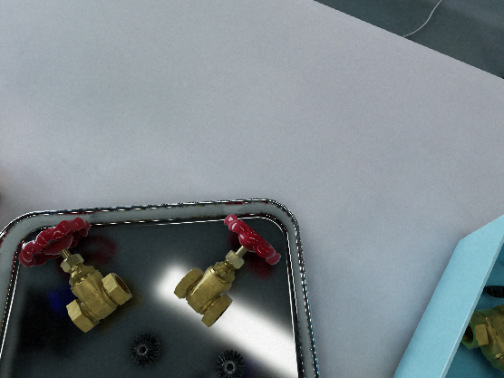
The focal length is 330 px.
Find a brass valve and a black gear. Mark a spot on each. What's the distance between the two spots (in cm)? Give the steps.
Brass valve: at (82, 281), depth ≈ 23.0 cm
Black gear: at (138, 350), depth ≈ 22.8 cm
Difference across the image ≈ 6.2 cm
Depth difference = 23.0 - 22.8 = 0.2 cm
Straight-line distance = √(difference across the image² + depth difference²) = √(6.2² + 0.2²) = 6.2 cm
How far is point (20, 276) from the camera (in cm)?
25.7
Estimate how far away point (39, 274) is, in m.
0.258
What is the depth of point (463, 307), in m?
0.199
